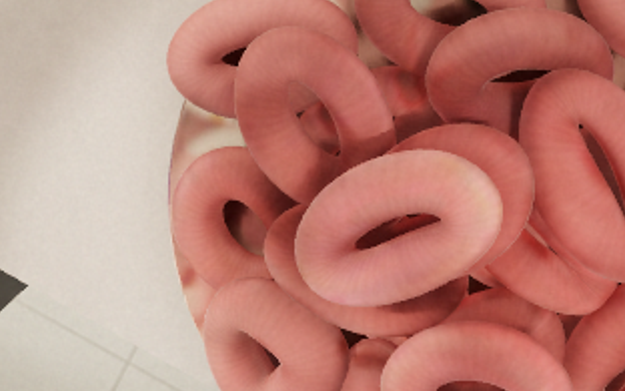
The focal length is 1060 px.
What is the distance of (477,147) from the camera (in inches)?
5.06

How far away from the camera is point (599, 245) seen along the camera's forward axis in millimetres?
129

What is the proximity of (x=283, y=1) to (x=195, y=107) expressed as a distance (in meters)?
0.02

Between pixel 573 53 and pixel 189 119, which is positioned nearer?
pixel 573 53

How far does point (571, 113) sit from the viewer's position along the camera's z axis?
0.13 m

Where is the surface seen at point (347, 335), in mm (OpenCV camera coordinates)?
(5, 22, 165)

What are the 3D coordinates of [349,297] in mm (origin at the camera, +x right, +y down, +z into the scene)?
(5, 13, 131)

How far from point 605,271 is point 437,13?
0.04 metres

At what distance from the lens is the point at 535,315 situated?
0.468 ft

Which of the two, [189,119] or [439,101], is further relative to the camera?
[189,119]

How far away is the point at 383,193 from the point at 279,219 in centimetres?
2.6

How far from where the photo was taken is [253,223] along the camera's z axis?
162 millimetres

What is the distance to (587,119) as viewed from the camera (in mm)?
130

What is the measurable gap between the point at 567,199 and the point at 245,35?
4.8 cm

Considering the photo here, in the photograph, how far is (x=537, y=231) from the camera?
0.14 m

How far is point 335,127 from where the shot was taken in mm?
146
